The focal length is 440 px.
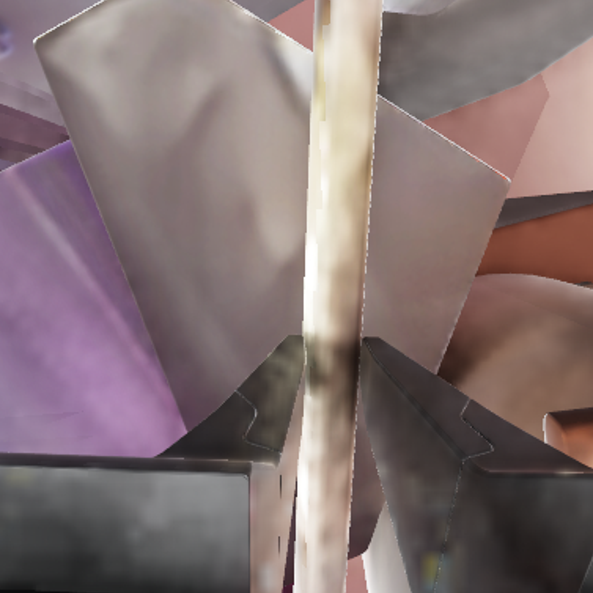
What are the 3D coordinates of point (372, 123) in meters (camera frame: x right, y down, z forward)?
(0.016, -0.038, 0.096)

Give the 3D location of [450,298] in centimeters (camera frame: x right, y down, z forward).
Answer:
(5.4, 0.0, 15.9)

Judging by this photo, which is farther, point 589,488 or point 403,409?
point 403,409

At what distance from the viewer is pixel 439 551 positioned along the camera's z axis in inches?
2.67

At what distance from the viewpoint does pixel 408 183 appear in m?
0.15

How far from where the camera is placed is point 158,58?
126 mm

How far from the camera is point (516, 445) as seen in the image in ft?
0.21

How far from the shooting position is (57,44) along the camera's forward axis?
0.400ft

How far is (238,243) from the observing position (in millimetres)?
145

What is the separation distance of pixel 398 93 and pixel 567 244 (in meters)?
0.28

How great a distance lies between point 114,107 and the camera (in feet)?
0.42

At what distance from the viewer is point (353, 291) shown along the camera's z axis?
0.340 ft

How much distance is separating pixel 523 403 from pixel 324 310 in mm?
88

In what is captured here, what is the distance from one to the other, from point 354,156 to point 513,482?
0.07 metres

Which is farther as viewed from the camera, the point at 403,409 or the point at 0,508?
the point at 403,409

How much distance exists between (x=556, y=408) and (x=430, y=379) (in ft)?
0.26

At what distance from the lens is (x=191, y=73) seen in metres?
0.13

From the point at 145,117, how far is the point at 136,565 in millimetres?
125

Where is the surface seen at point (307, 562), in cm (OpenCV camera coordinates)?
(0.2, 6.9, 11.8)

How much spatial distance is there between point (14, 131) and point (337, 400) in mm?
382

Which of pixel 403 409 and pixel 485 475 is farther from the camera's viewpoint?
pixel 403 409
